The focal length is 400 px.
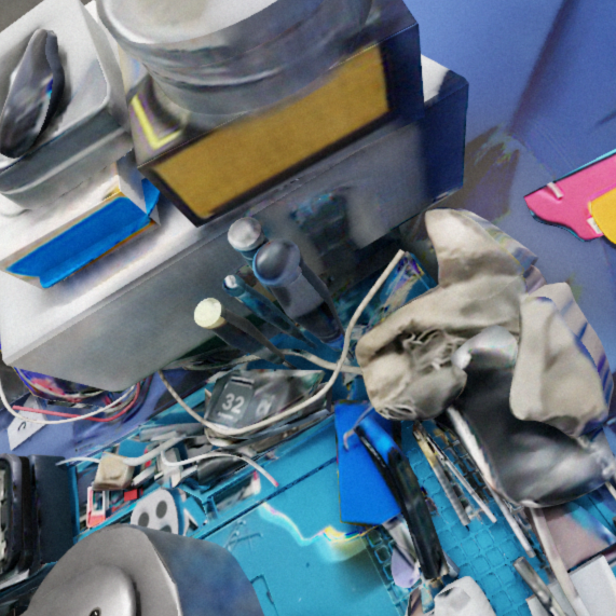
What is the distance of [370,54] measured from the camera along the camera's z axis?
136mm

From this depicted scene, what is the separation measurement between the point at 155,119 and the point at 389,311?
177mm

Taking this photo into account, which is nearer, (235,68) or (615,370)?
(235,68)

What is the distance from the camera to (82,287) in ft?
0.624

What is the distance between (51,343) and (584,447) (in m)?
0.261

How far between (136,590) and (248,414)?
0.134 metres

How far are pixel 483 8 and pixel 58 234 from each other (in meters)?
0.394

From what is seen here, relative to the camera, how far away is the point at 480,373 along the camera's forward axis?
195 millimetres

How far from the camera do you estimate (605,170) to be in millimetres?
262

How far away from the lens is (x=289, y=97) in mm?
141

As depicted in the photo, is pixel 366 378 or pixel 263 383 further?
pixel 263 383

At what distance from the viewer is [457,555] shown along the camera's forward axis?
0.674 feet

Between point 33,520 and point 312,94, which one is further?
point 33,520

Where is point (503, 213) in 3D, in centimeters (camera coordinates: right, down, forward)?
(13.8, -6.6, 27.6)

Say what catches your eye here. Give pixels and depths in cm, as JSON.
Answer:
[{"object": "crumpled cloth", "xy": [418, 361], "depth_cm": 20.9}, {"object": "grey box", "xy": [343, 231], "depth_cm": 21.7}]

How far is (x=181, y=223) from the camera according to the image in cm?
18.6

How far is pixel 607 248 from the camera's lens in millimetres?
243

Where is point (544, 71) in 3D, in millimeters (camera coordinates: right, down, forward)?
(186, -184, 311)
